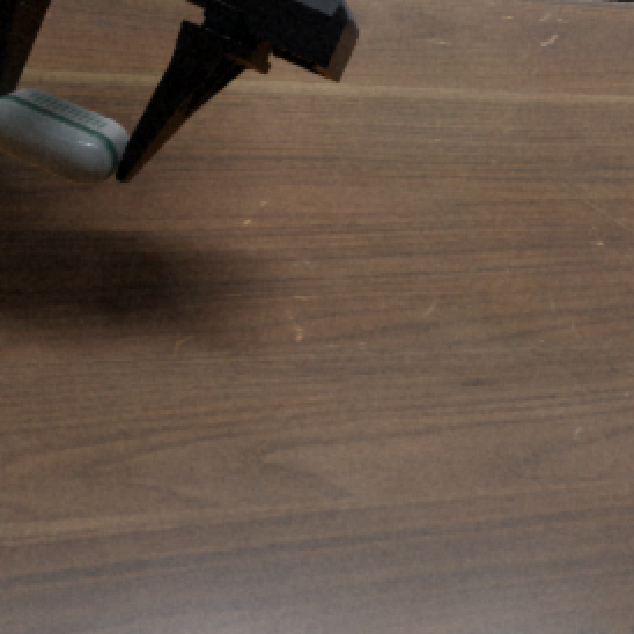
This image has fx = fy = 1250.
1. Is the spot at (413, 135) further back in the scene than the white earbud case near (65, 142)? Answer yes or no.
yes
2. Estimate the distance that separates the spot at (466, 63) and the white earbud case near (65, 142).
about 34.5 cm
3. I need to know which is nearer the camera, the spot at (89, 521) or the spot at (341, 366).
the spot at (89, 521)
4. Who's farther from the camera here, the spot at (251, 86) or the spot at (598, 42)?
the spot at (598, 42)
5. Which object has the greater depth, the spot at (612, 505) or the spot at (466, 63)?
the spot at (466, 63)
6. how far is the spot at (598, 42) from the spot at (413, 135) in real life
about 20.1 cm
